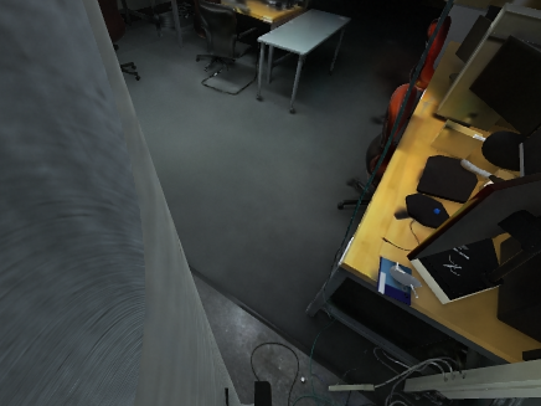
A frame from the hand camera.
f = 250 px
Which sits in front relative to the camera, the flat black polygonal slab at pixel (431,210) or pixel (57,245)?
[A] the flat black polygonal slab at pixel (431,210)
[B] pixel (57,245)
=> [B]
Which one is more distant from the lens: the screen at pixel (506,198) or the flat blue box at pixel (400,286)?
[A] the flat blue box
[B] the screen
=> [A]
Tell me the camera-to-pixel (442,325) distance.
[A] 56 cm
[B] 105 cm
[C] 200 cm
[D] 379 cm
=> [B]
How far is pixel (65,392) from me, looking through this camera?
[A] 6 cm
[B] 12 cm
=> [B]
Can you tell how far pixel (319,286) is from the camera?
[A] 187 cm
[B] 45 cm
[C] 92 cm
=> [A]
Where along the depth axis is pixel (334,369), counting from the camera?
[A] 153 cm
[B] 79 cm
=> [A]
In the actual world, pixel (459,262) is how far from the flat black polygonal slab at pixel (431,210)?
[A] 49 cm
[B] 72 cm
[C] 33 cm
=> [C]
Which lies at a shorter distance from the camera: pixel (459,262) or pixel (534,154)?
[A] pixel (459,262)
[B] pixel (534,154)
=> [A]
